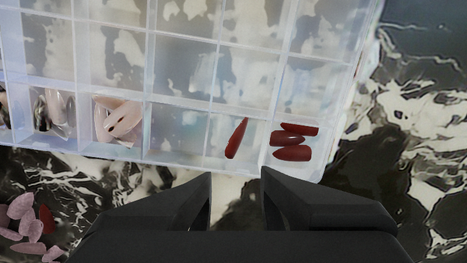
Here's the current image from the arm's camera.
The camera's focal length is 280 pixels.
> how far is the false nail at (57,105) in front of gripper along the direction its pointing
22 mm ahead.
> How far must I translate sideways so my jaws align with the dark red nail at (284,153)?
29 mm to the right, more or less.
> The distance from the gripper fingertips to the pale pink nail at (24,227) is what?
Roughly 147 mm.
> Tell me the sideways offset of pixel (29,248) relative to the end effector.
Should be 138 mm to the left.
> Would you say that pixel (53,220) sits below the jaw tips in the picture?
Yes.
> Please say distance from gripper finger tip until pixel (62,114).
I estimate 101 mm.
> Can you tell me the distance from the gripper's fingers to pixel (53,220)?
My estimate: 130 mm.
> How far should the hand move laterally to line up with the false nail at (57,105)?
96 mm to the left, approximately.
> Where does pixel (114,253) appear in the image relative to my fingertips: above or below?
Pixel (114,253) appears below the fingertips in the image.
